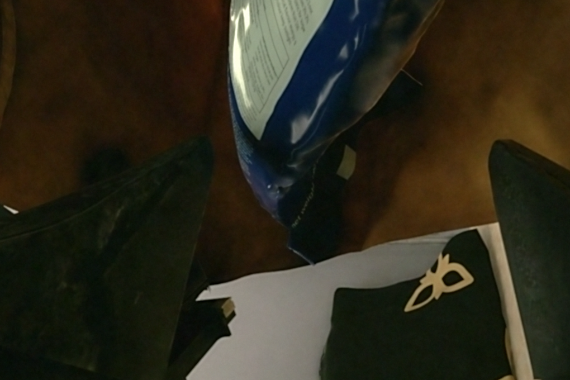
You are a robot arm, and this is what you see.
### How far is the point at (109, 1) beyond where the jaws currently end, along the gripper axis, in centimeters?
11.5 cm

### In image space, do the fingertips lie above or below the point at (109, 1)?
below

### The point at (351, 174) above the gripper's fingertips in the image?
no

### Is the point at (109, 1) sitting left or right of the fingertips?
left

